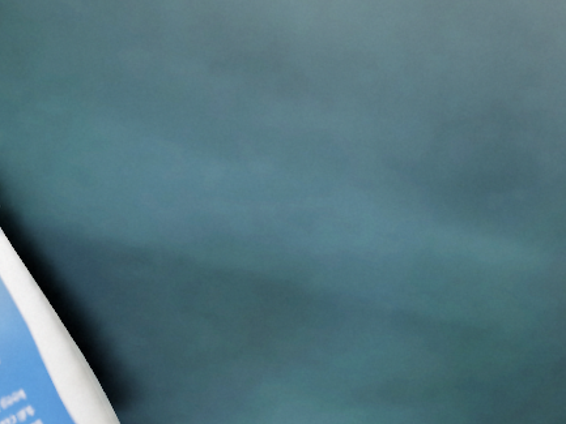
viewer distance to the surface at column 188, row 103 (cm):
16.8
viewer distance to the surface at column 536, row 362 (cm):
20.8
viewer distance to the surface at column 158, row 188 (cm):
17.9
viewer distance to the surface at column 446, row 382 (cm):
21.1
